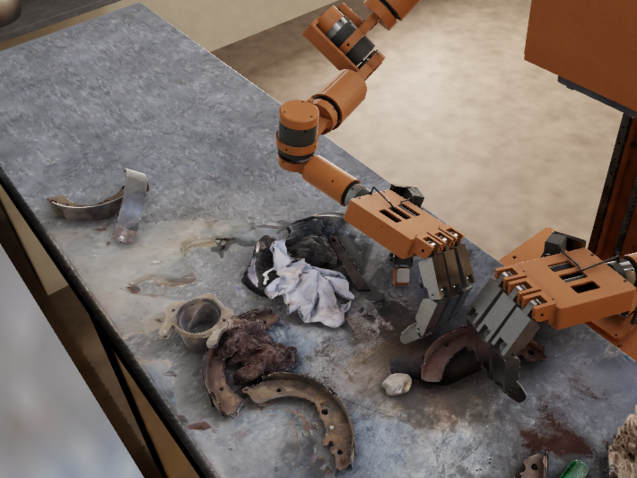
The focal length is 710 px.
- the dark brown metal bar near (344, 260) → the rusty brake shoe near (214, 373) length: 1 foot
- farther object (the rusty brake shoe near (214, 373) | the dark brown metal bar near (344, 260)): the dark brown metal bar
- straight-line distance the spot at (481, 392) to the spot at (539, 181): 6 feet
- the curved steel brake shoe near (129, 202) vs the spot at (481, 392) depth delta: 1 foot
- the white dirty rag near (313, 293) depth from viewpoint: 4 feet
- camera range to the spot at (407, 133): 10 feet
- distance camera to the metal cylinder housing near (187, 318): 4 feet
